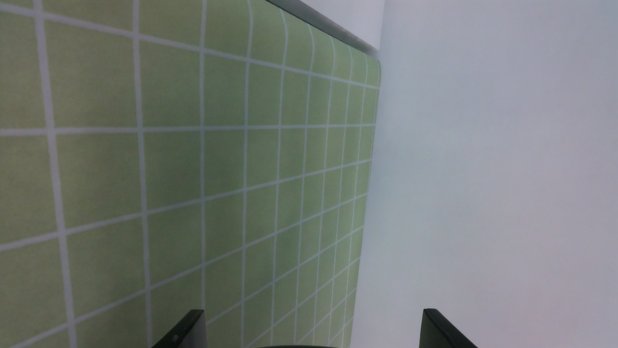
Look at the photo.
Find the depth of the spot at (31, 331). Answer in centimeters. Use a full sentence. The spot at (31, 331) appears at a camera distance of 14.6 centimeters.
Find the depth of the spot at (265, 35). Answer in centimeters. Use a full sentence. The spot at (265, 35) appears at a camera distance of 23.5 centimeters.
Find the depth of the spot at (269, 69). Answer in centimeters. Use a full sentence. The spot at (269, 69) appears at a camera distance of 24.8 centimeters.
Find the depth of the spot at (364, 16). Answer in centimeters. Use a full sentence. The spot at (364, 16) appears at a camera distance of 37.2 centimeters.
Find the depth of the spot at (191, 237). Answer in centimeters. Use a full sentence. The spot at (191, 237) appears at a camera distance of 21.2 centimeters.
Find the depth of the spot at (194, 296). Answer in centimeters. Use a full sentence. The spot at (194, 296) appears at a camera distance of 22.2 centimeters.
